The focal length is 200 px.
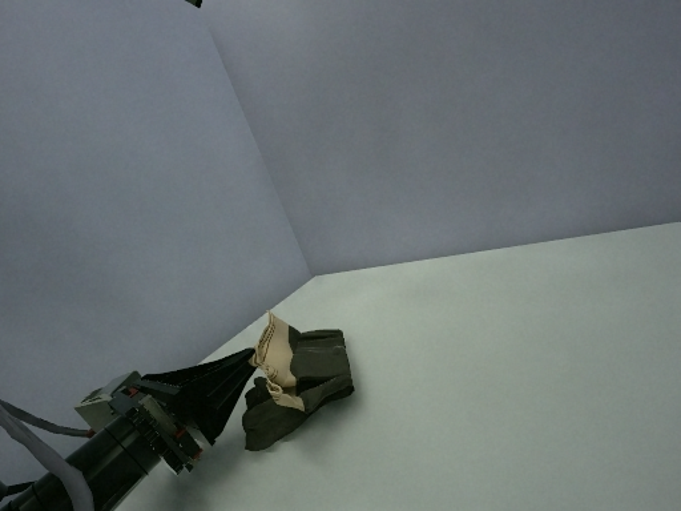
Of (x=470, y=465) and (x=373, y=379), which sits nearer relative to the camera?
(x=470, y=465)

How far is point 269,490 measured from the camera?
17.2 centimetres

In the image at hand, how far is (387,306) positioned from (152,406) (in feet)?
1.06

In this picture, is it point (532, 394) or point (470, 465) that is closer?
point (470, 465)

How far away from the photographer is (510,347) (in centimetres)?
21.0

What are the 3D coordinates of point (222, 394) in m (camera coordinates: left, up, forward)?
(0.125, -0.148, 0.211)

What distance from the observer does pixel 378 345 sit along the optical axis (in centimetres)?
28.8

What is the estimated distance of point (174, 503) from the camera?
0.627ft

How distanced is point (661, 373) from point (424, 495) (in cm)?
19.8

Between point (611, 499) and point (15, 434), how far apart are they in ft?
1.21

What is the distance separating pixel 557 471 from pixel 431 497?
0.263 ft

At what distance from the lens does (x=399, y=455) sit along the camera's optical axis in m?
0.16

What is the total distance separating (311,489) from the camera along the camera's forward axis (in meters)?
0.16

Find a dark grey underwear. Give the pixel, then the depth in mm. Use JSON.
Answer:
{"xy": [291, 399], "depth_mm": 180}

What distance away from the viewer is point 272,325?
282 millimetres

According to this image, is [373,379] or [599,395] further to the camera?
[373,379]

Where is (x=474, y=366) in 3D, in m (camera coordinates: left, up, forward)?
(-0.139, -0.115, 0.206)

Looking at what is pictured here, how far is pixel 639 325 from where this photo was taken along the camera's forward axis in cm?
18.4
